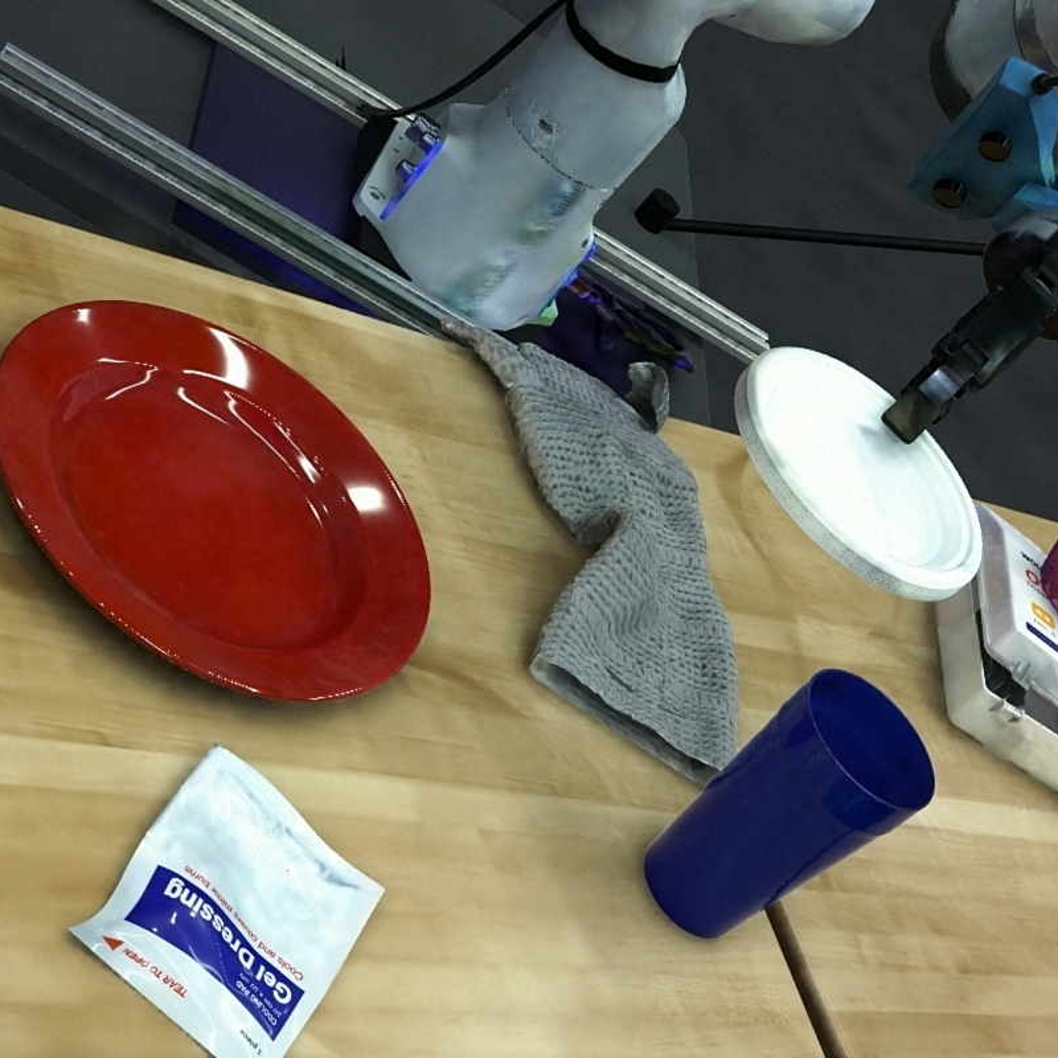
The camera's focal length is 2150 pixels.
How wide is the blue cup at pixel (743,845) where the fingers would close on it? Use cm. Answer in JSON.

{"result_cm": 7.5}

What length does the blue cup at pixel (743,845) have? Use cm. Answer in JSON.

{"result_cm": 16.6}

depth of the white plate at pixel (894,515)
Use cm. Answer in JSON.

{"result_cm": 110.5}

